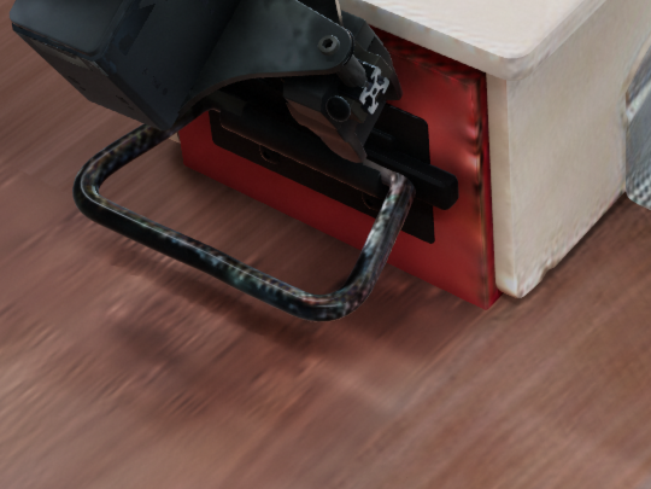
> Range to the surface at x=471, y=361?
(A) 75.7 centimeters
(B) 299.5 centimeters
(C) 189.4 centimeters
(D) 119.8 centimeters
(A)
> Tell me the distance between the surface at x=616, y=178 and the surface at x=556, y=33.
(A) 10.3 centimeters
(B) 19.2 centimeters
(C) 66.4 centimeters
(D) 35.7 centimeters
(A)
> Would the surface at x=556, y=33 be more than 100 centimeters from the camera in this shot?
(A) Yes
(B) No
(B)
> distance camera the surface at x=62, y=467
(A) 73.9 centimeters
(B) 155.9 centimeters
(C) 328.6 centimeters
(D) 693.0 centimeters
(A)
> Using depth, how far is the surface at x=471, y=361 from the surface at x=475, y=223?
(A) 7.0 centimeters
(B) 11.9 centimeters
(C) 2.4 centimeters
(D) 4.1 centimeters
(D)
